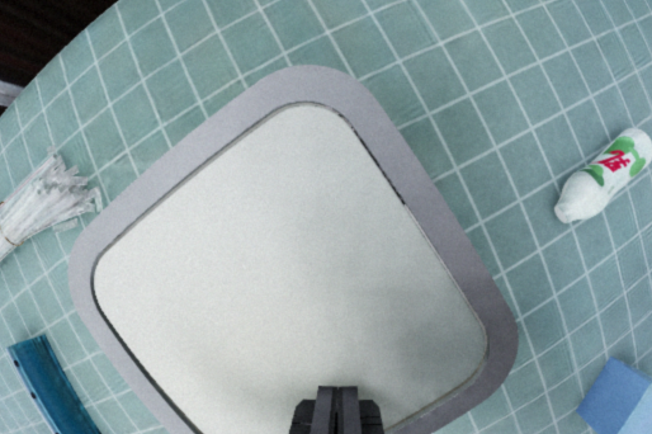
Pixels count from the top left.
[INFO] lateral correction for the small white bottle seen at <624, 160>: right
[INFO] TCP correction for the spot at pixel <203, 387>: left by 50 millimeters and up by 5 millimeters
[INFO] horizontal and vertical fingertip correction for the blue cube block seen at <620, 394>: right by 266 millimeters and down by 113 millimeters
[INFO] lateral move to align with the white bin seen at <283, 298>: left by 18 millimeters
[INFO] the small white bottle seen at <624, 160> z-depth: 242 millimeters
[INFO] required vertical gripper shift to the white bin, wrist frame: up by 42 millimeters
[INFO] camera range to the blue cube block seen at <620, 394>: 255 millimeters
